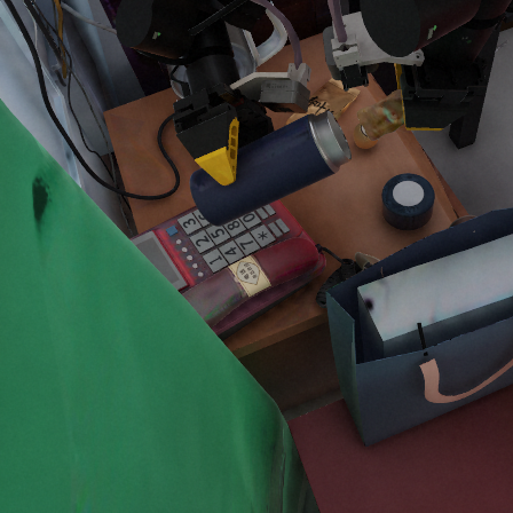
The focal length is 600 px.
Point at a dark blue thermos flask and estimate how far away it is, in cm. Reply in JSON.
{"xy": [320, 148], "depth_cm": 58.4}
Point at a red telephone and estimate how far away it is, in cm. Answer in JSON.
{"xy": [223, 290], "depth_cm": 65.5}
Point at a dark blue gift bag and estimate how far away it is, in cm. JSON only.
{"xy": [483, 299], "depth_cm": 58.4}
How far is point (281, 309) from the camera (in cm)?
72.1
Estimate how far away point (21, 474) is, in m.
0.239
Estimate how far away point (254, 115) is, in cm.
65.9
